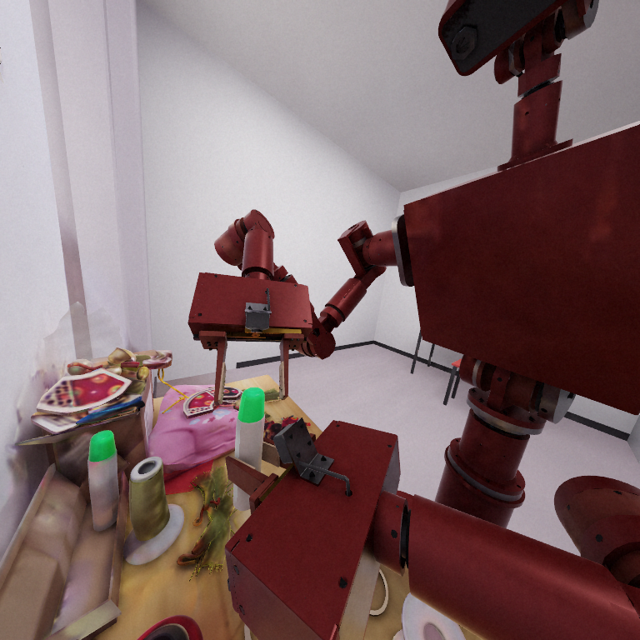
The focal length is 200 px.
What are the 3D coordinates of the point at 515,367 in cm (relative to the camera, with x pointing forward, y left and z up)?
(32.4, -32.1, -7.9)

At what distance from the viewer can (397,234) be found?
0.402 meters

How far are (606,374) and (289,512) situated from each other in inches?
15.21

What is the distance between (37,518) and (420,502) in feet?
1.371

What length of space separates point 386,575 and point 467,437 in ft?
1.042

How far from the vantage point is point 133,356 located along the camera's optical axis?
1.263 ft

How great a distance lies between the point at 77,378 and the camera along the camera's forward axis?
0.297 m

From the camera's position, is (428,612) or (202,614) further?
(202,614)

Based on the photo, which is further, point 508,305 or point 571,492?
point 508,305

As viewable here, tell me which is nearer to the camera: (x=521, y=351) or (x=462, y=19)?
(x=462, y=19)

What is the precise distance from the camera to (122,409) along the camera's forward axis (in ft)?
1.007

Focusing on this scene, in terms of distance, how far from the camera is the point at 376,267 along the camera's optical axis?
0.619m

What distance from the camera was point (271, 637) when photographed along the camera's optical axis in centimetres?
10.1

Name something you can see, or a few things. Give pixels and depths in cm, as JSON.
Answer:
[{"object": "red sheet", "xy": [177, 484], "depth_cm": 33.6}, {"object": "green capped bottle", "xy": [107, 488], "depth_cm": 26.1}, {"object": "red fan pendant", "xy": [194, 408], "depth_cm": 40.3}, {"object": "green tassel", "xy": [219, 522], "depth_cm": 28.9}, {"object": "olive thread spool", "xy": [160, 535], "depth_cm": 26.2}]

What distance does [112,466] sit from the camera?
0.261 metres

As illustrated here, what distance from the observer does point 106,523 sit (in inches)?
10.54

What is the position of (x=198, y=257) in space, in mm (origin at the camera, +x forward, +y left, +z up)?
(1779, 1096, 561)

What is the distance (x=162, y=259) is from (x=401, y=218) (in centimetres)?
193.4
